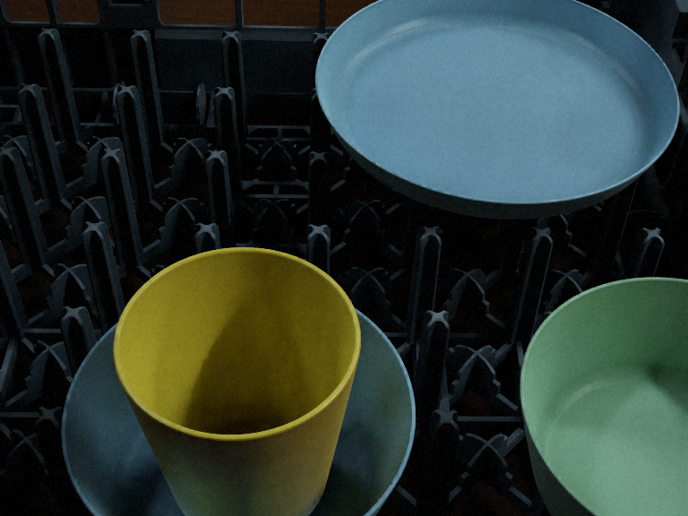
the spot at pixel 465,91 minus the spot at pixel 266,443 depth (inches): 9.8
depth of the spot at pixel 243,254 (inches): 13.3
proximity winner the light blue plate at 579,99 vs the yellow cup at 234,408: yellow cup
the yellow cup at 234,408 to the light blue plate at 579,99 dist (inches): 10.5
